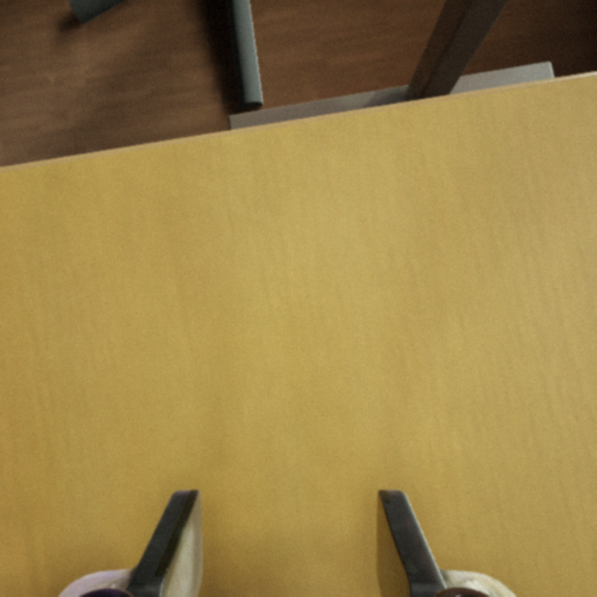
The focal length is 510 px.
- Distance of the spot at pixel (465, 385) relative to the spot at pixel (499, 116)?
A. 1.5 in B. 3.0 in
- B
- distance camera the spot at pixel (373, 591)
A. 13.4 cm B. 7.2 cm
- A
